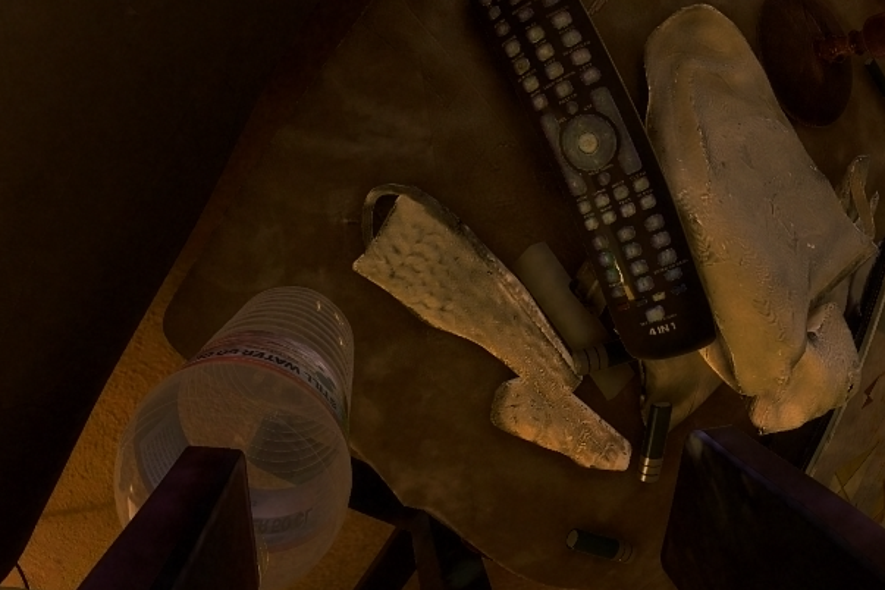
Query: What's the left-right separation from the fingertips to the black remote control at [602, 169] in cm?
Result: The arm's lateral step to align the jaws with the black remote control at [602, 169] is 8.9 cm to the right.
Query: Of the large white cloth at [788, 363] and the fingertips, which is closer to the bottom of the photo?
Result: The fingertips are nearer the bottom of the photo than the large white cloth at [788, 363].
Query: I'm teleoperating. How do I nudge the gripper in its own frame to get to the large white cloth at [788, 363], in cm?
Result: The hand-frame displacement from the fingertips to the large white cloth at [788, 363] is 17.3 cm to the right, 3.0 cm down and 13.0 cm forward.
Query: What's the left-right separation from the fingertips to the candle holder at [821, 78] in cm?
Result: The arm's lateral step to align the jaws with the candle holder at [821, 78] is 26.4 cm to the right.
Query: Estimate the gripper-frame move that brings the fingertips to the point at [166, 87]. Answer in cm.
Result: In gripper coordinates, the offset from the fingertips to the point at [166, 87] is 8.2 cm to the left, 7.7 cm up and 11.4 cm forward.
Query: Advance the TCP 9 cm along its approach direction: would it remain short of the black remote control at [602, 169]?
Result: Yes
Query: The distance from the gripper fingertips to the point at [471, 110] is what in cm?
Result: Measured at the fingertips, my distance to the point at [471, 110] is 23.2 cm.
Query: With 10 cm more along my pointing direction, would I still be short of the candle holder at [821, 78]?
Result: Yes
